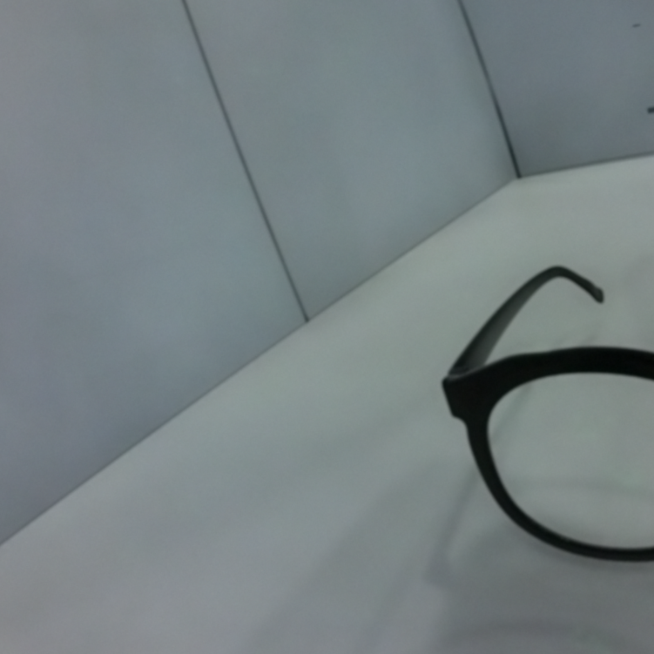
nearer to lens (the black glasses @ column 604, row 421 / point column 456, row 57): black glasses @ column 604, row 421
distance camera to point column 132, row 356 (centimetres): 31.5
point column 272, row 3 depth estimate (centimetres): 38.3
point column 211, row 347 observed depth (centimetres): 35.3
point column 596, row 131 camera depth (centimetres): 55.7
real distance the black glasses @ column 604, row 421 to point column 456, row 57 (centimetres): 58.9
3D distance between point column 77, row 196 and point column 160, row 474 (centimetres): 16.5
